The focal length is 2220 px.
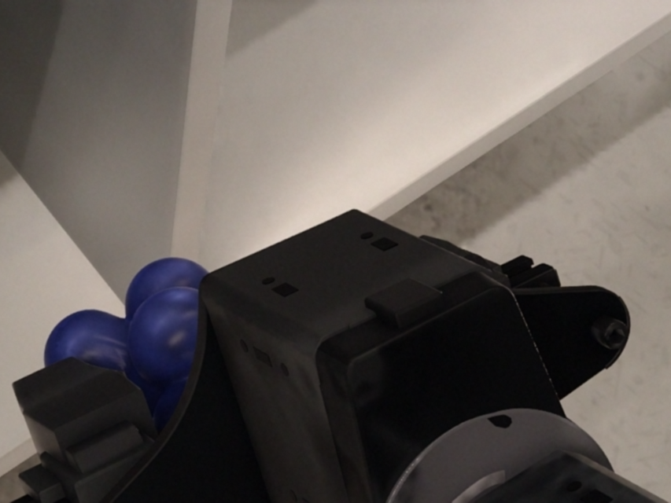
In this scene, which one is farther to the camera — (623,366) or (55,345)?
(623,366)

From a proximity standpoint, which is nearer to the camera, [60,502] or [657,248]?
[60,502]

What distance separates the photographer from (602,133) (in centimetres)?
76.3

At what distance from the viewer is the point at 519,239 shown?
0.741 m

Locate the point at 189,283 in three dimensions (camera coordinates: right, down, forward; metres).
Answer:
(-0.025, 0.006, 0.385)

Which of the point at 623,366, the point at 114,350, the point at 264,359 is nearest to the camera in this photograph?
the point at 264,359

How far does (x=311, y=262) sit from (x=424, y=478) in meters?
0.039

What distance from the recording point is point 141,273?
388mm

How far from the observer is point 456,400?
284 millimetres

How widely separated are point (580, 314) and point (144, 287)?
8.2 cm

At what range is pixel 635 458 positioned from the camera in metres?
0.711

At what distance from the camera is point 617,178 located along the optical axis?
75.5cm

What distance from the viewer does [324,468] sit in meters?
0.297

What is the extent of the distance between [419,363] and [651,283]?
0.468 meters

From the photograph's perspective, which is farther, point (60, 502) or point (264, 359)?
point (60, 502)

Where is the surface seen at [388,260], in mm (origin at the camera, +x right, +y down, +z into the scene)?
(7, 1, 301)

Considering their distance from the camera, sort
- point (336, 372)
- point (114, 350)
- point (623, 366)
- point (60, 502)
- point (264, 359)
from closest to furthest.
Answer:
point (336, 372), point (264, 359), point (60, 502), point (114, 350), point (623, 366)

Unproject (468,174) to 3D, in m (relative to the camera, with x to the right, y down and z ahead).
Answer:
(0.045, -0.026, 0.749)

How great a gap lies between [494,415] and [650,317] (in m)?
0.454

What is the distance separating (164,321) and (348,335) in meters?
0.090

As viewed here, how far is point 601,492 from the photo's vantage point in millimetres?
276

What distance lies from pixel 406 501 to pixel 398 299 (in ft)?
0.085

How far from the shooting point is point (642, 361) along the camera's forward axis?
0.726 metres
